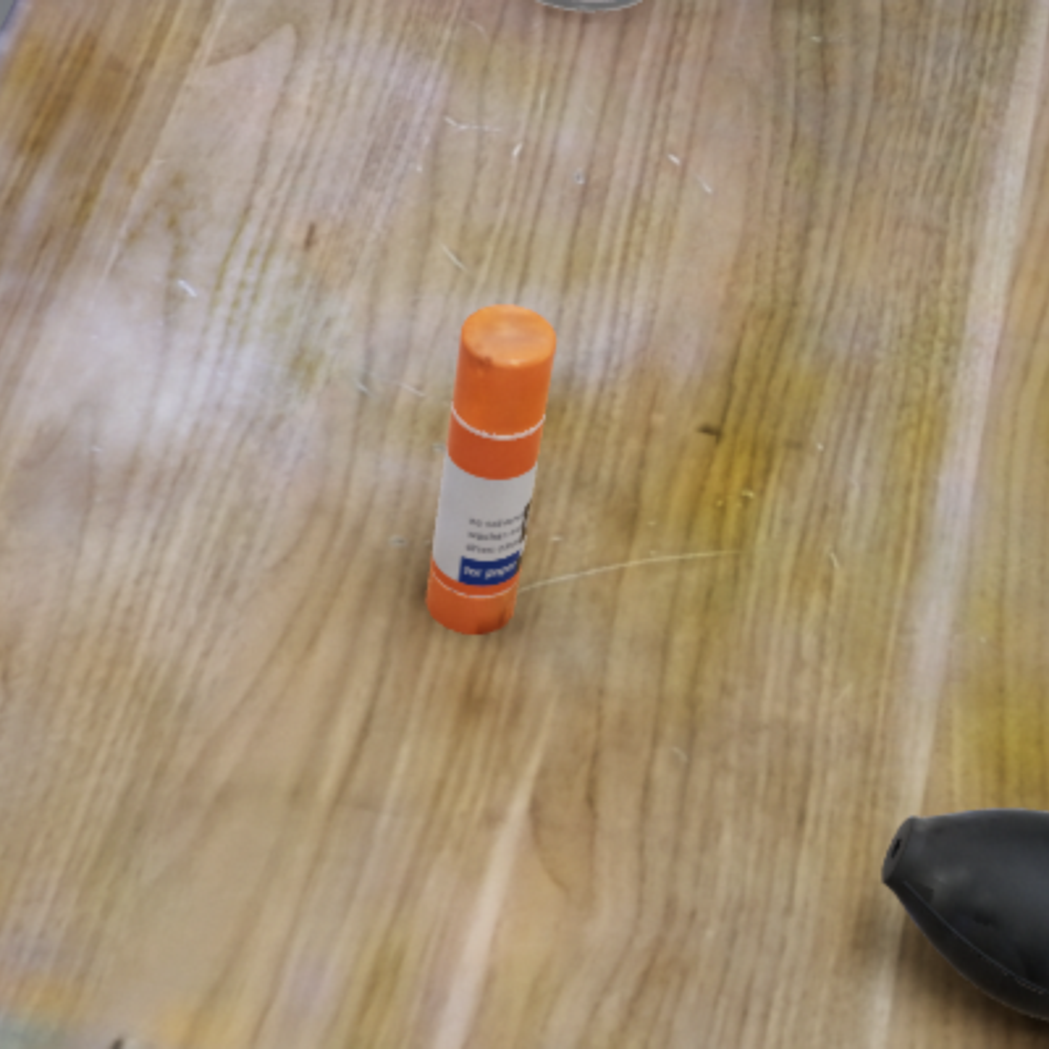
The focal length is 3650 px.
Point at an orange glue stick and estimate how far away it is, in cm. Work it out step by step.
Pixel: (483, 541)
Endpoints: (438, 513), (527, 526)
Size in the image = sqrt((527 - 438)**2 + (526 - 513)**2) = 90 px
Physical size ~ 2.5 cm
Distance = focal length * physical size / size in the image = 3650 * 2.5 / 90 = 101.4 cm
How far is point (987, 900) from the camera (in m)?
0.94
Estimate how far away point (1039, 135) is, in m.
1.26
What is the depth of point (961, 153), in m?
1.25
